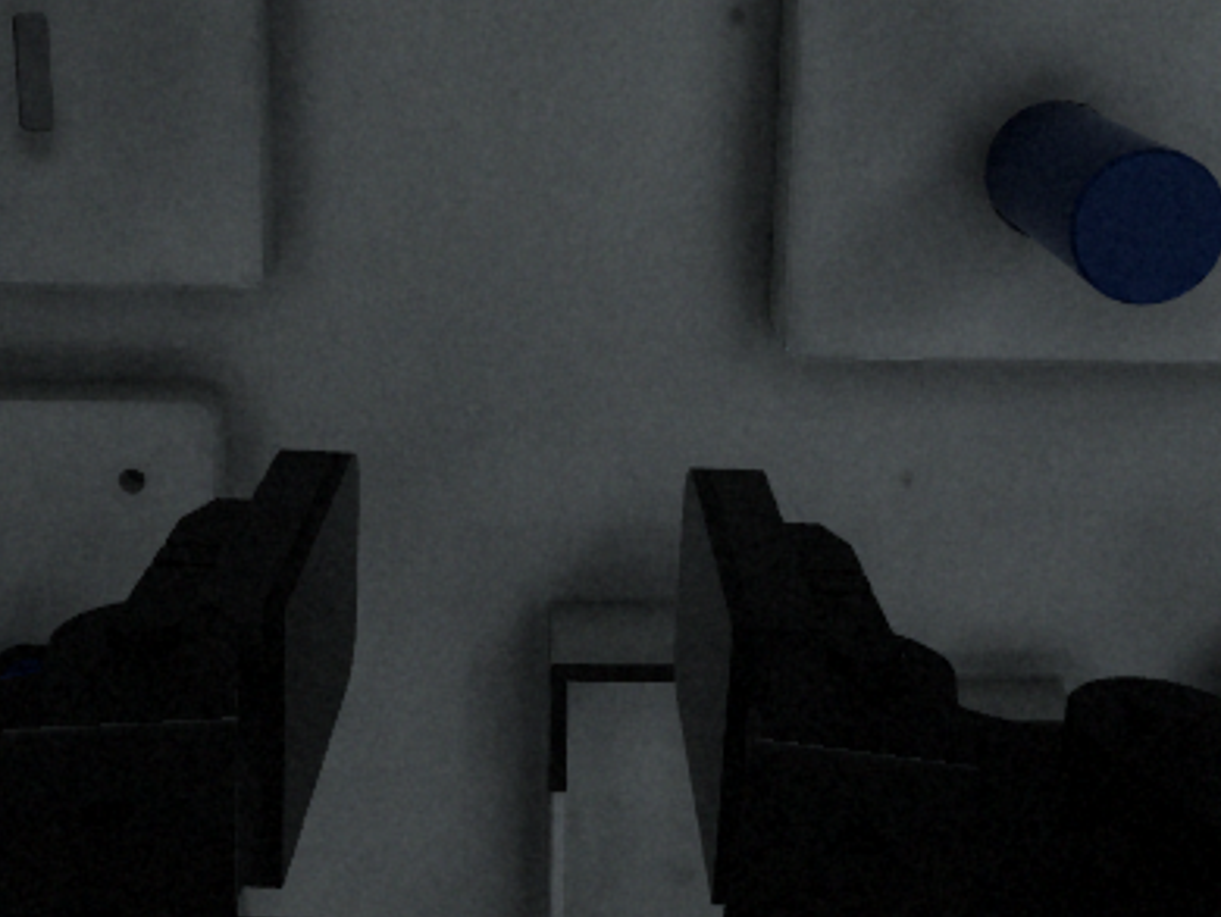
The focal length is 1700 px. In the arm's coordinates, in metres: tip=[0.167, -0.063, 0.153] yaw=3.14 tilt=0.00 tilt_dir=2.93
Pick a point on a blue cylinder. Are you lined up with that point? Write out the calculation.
Blue cylinder: pixel (1131, 201)
Where the gripper would land: (533, 358)
Error right in the picture ≈ 0.059 m
Error up in the picture ≈ 0.033 m
Picture right, in the arm's axes = (cos(yaw), sin(yaw)) = (cos(3.14), sin(3.14)) = (-1.000, 0.002)
Picture up, in the arm's axes = (-sin(yaw), cos(yaw)) = (-0.002, -1.000)
Move = error right × picture right + error up × picture up = 0.059 × (-1.000, 0.002) + 0.033 × (-0.002, -1.000) = (-0.059, -0.033) m
Goal = tip + move = (0.167, -0.063) + (-0.059, -0.033) = (0.108, -0.096) m
Distance to move = √((-0.059)² + (-0.033)²) = 0.068 m
Lined up (within 0.02 m)? 0.068 ≥ 0.02, so no
